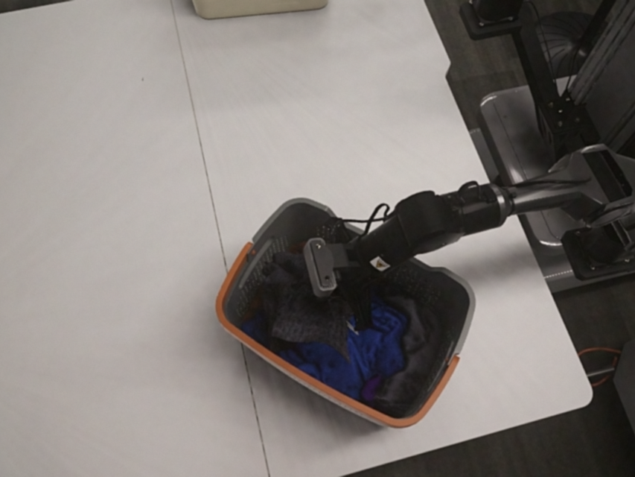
need distance the dark gray towel at (313, 324) to the spot at pixel (529, 33)
Round it. Write numbers in words.
Answer: ninety-four centimetres
Please report the distance between the lens and the spot at pixel (147, 86). Round it. Write numbers in words.
Answer: one hundred thirty-one centimetres
Along the viewing direction, how far away is the gray perforated plastic basket at (444, 299)? Round it. Write numbers in words.
Answer: one hundred centimetres
The dark gray towel at (313, 324) is it farther from camera than the spot at pixel (1, 139)? Reply YES or NO.
Answer: NO
